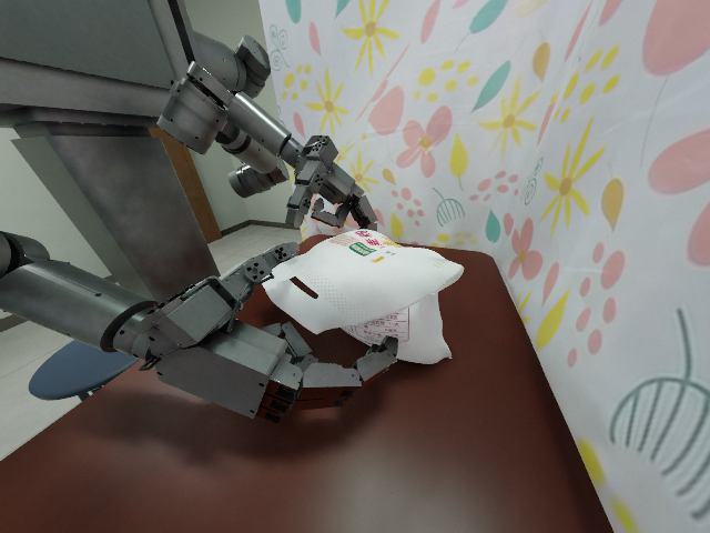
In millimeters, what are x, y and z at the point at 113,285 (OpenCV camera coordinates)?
(-224, 18, 190)

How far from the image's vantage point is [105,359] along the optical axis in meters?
0.662

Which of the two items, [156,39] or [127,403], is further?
[156,39]

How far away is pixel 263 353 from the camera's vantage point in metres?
0.171

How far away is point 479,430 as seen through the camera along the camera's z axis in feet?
0.782

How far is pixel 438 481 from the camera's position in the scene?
20.4cm

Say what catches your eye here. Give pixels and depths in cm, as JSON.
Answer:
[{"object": "white flour bag", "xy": [364, 271], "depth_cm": 23.9}]

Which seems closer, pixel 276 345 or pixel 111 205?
pixel 276 345

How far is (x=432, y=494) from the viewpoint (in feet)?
0.643

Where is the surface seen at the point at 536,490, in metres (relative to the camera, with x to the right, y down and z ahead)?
(0.174, 0.214, 0.196)

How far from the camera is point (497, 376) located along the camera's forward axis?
0.956ft

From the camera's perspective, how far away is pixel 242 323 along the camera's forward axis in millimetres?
183

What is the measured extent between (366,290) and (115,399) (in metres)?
0.378

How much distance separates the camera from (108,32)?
292 millimetres

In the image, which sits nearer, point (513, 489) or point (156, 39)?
point (513, 489)

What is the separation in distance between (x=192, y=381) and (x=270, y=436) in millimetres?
117

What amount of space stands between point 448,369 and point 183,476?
0.336 m

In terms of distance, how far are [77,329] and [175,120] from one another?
30.5 cm
